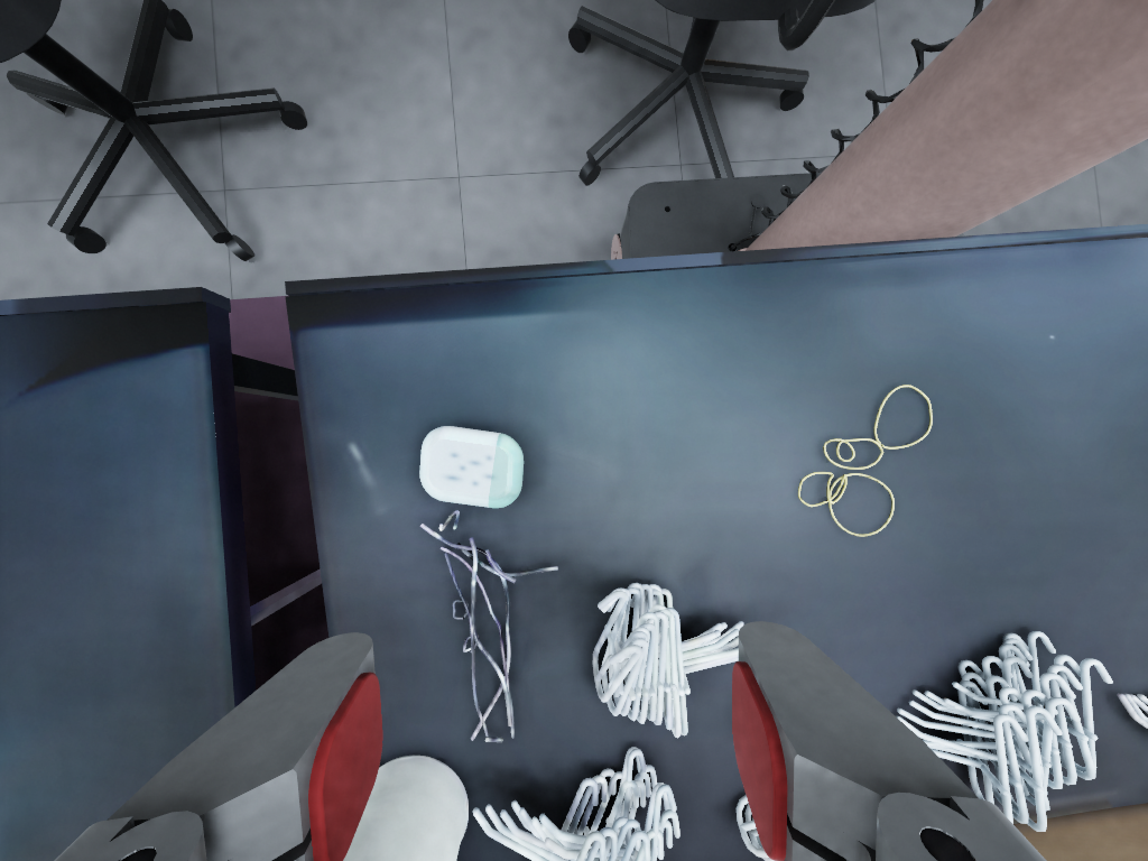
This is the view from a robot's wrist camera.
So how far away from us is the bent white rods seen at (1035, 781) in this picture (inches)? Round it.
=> 8
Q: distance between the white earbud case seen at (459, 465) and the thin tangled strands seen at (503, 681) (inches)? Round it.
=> 5
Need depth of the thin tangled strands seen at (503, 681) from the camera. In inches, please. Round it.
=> 8
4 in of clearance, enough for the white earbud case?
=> Yep.
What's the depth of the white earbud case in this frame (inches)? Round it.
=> 8
